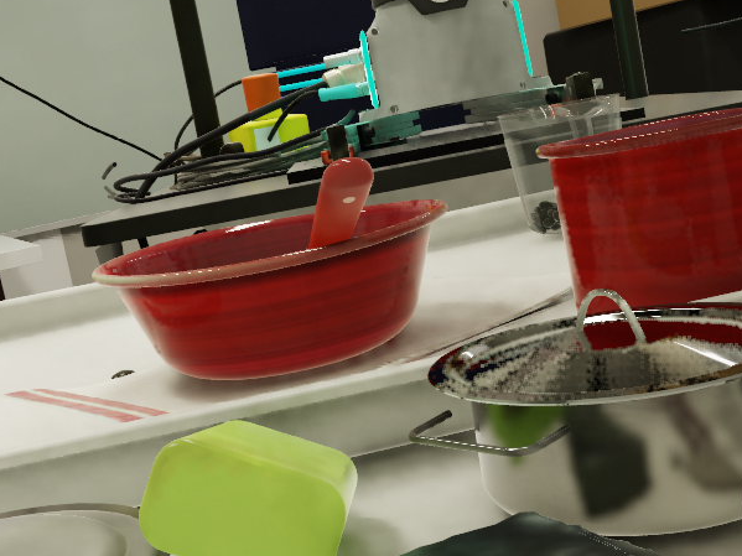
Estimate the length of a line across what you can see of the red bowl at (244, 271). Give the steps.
Actual size ≈ 12.7 cm
Opposite edges: (135, 320), (423, 272)
Size in pixels = √((423 - 135)² + (320 - 272)²) = 292 px
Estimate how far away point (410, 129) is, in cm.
115.3
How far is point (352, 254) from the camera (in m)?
0.441
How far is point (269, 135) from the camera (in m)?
1.159
